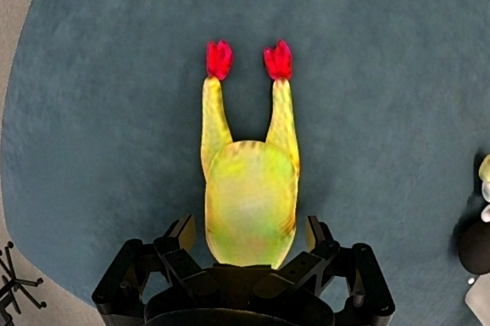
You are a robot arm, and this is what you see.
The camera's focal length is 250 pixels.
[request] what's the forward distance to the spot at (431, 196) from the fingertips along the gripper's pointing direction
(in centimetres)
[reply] Close to 3.1 cm.
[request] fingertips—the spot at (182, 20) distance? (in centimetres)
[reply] I'd put it at 17.6 cm.
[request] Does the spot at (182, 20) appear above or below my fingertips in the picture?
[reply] In the picture, the spot at (182, 20) is above the fingertips.
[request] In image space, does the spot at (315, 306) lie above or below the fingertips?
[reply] In the photo, the spot at (315, 306) is below the fingertips.
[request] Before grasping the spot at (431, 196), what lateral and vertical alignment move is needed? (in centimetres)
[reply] Slide 18.5 cm to the right and 0.2 cm up.
